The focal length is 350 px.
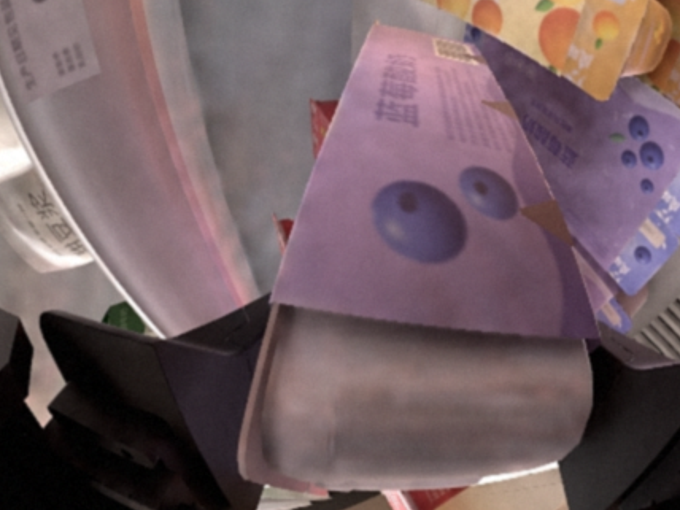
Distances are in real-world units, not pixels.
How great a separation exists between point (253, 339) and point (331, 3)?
684 millimetres

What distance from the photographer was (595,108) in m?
0.169

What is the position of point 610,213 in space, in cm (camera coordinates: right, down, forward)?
(18.0, -2.6, 18.5)

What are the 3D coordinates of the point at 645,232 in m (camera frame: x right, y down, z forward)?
(0.191, -0.012, 0.162)

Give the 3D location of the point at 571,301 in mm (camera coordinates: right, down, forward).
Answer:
(46, 10, 60)

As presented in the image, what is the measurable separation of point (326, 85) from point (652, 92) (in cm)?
65.0

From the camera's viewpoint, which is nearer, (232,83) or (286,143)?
(232,83)

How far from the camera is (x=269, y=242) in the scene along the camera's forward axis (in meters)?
0.968

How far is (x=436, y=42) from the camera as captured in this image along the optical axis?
0.536 ft

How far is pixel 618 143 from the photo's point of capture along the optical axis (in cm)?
16.1

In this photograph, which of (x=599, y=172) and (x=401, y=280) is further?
(x=599, y=172)

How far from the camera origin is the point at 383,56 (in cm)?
13.6

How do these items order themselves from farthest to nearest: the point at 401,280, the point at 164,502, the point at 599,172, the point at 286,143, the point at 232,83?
the point at 286,143 → the point at 232,83 → the point at 599,172 → the point at 401,280 → the point at 164,502

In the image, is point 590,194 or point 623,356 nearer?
point 623,356

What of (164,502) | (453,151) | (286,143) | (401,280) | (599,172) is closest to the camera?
(164,502)

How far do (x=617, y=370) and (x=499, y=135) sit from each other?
0.255 feet

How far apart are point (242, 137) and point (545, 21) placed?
0.673 metres

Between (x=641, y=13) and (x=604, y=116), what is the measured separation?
0.105 m

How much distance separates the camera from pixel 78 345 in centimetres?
4.2

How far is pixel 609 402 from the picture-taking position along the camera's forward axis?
0.175ft

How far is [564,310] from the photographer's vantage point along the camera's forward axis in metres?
0.058

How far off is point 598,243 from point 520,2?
172 mm

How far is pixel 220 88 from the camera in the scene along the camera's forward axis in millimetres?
602
